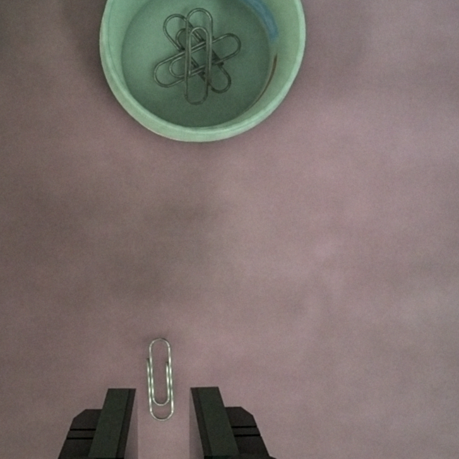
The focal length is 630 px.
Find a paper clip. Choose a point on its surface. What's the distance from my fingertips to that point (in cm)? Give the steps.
Where the fingertips would meet: pixel (163, 439), depth: about 14.6 cm
Paper clip: pixel (168, 385), depth: about 19.8 cm
Ahead = object depth - fingertip depth = 19.8 - 14.6 = 5.2 cm
Right of the fingertips: about 0.0 cm
Down from the fingertips: about 0.2 cm
Straight-line distance = sqrt(ahead^2 + right^2 + down^2) = sqrt(5.2^2 + 0.0^2 + 0.2^2) = 5.2 cm
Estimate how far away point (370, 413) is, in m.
0.204
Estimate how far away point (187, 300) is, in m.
0.198
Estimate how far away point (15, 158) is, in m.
0.191
